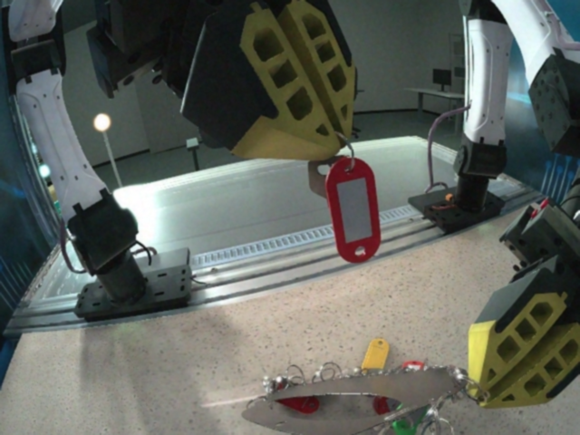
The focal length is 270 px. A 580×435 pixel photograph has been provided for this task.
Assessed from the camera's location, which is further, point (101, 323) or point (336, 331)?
point (101, 323)

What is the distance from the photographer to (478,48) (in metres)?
0.273

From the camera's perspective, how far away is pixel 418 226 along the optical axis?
0.446m

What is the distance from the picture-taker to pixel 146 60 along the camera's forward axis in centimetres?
8.3

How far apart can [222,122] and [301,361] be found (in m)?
0.251

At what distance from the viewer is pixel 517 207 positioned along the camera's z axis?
1.538 ft

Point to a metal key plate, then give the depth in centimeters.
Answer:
(418, 395), 11.4 centimeters

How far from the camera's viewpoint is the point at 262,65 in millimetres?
73

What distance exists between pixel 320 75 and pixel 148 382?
32.7 cm

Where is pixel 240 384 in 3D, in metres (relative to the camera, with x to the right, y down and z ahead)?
(-0.051, 0.171, 0.236)

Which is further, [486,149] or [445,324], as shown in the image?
[486,149]

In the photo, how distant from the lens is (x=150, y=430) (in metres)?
0.183

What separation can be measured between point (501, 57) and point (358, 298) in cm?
40.3

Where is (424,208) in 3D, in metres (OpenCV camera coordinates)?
(0.247, -0.016, 0.451)

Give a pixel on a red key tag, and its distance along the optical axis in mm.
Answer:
[352, 201], 114 mm

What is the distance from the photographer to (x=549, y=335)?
81 millimetres

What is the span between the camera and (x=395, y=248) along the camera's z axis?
40.1 centimetres

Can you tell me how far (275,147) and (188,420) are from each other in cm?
26.4
